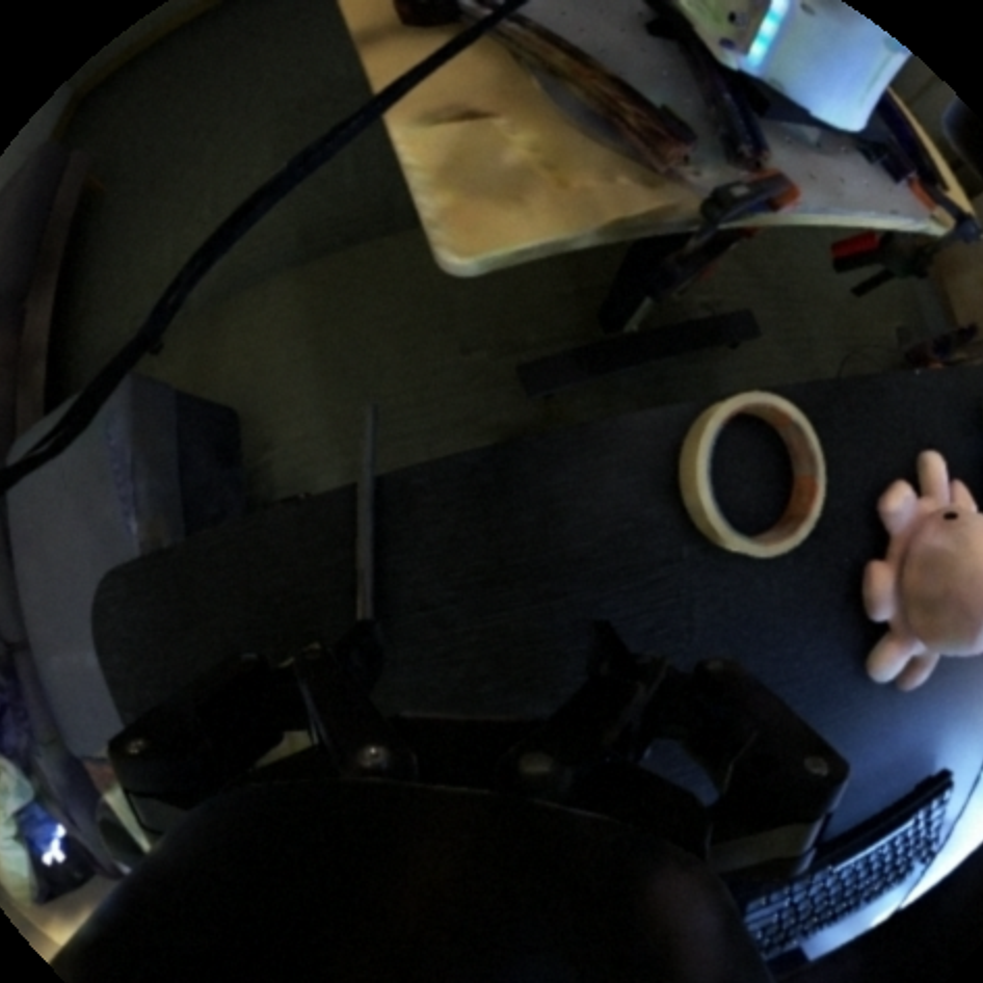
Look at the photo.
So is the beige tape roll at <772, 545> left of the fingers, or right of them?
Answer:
right
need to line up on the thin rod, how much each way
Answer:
left by 2.7 inches / up by 3.8 inches
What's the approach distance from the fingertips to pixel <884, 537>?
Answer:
3.0 inches
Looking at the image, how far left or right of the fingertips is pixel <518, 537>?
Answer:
right by 0.6 inches
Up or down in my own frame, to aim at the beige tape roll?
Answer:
up
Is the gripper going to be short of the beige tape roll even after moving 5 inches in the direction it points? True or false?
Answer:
false
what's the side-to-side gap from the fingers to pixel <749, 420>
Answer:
right by 6.2 inches
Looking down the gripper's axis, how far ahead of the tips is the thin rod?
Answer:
2.9 inches
